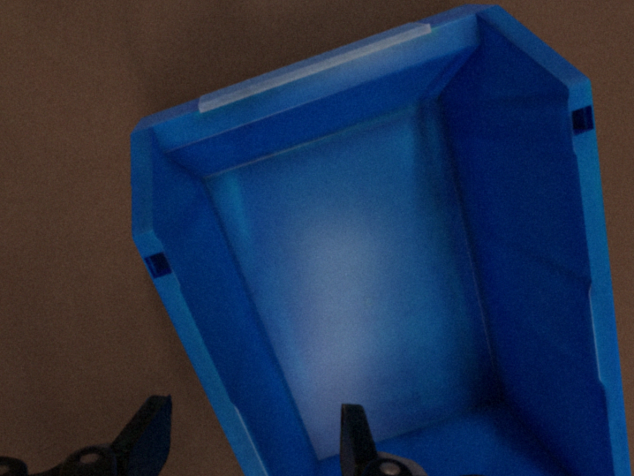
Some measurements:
Relative to my gripper, is the spot at pixel column 606, row 458 on the left or the right?
Right
What distance separates the spot at pixel column 606, row 458 from the camera (centimeters)? No need to be exact.
30 centimetres
To aim straight at the spot at pixel column 606, row 458, how far up or down in the gripper's frame should the gripper travel (centimeters)? No need to be exact.
9 centimetres down
